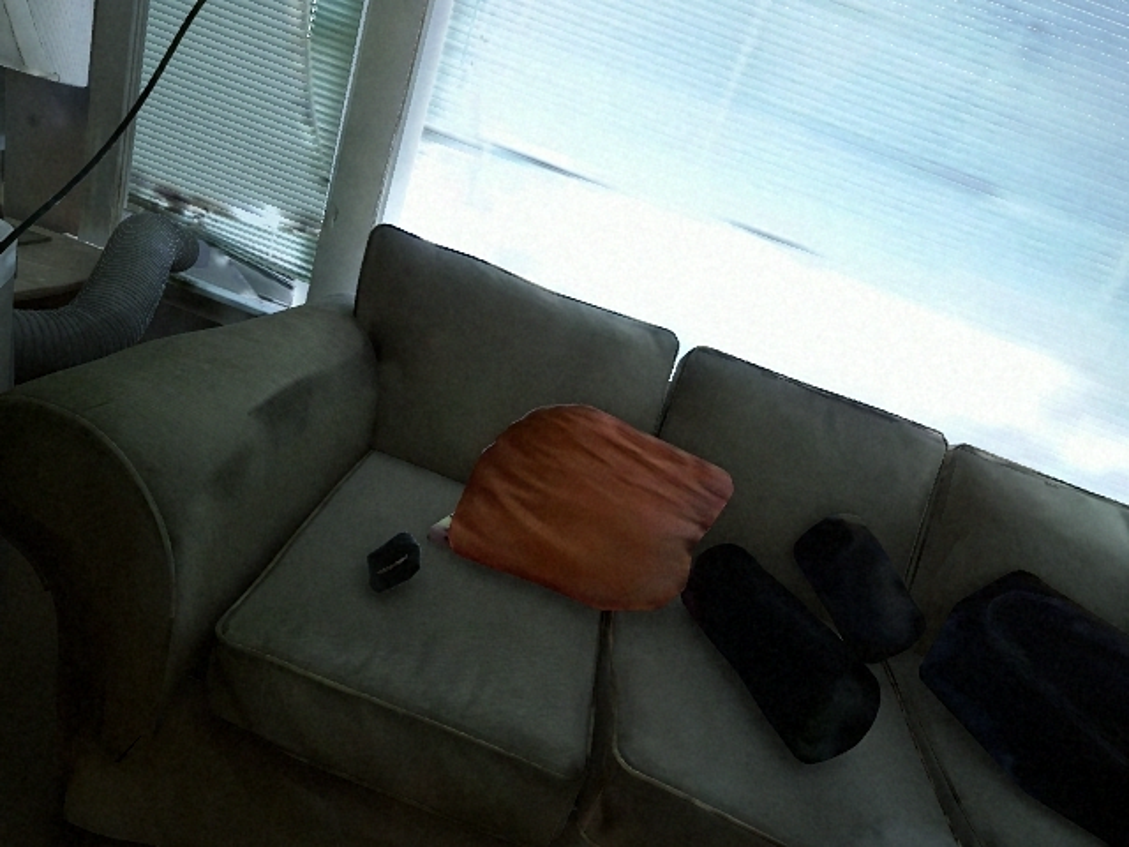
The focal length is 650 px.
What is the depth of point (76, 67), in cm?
137.8
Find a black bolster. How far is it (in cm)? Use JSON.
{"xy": [808, 666], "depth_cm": 91.8}
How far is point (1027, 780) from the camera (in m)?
1.016
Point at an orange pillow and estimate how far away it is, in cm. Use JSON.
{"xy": [611, 477], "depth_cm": 116.4}
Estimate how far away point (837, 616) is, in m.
1.202
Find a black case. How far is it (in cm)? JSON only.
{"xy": [388, 570], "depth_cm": 95.7}
